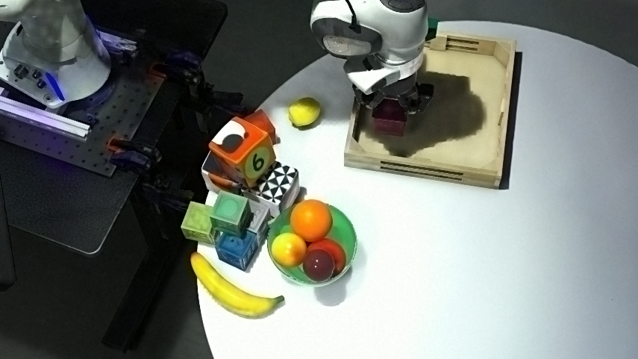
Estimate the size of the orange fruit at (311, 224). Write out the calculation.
Physical size ≈ 7.1 cm
Endpoints: (311, 199), (311, 241)
Size in the image = 241 − 199 = 42 px
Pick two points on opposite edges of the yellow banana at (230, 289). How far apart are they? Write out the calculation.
Physical size ≈ 15.3 cm
Endpoints: (193, 270), (270, 309)
Size in the image = √((270 − 193)² + (309 − 270)²) = 86 px
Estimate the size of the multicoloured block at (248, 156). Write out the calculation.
Physical size ≈ 10.6 cm
Endpoints: (220, 130), (264, 171)
Size in the image = √((264 − 220)² + (171 − 130)²) = 60 px
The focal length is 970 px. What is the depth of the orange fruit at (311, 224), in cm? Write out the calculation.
Depth = focal length × physical size ÷ size in the image = 970 × 7.1 ÷ 42 = 164.0 cm
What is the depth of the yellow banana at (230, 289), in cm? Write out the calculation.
Depth = focal length × physical size ÷ size in the image = 970 × 15.3 ÷ 86 = 172.6 cm
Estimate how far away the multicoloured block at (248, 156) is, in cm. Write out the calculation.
Depth = focal length × physical size ÷ size in the image = 970 × 10.6 ÷ 60 = 171.4 cm
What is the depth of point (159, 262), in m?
2.433
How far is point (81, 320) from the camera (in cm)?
248.0
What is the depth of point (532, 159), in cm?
177.9
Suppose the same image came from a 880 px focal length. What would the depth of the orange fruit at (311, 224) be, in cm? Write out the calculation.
Depth = focal length × physical size ÷ size in the image = 880 × 7.1 ÷ 42 = 148.8 cm
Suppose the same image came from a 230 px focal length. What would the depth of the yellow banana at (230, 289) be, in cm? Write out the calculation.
Depth = focal length × physical size ÷ size in the image = 230 × 15.3 ÷ 86 = 40.9 cm
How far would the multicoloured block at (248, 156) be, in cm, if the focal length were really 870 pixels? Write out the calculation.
Depth = focal length × physical size ÷ size in the image = 870 × 10.6 ÷ 60 = 153.7 cm
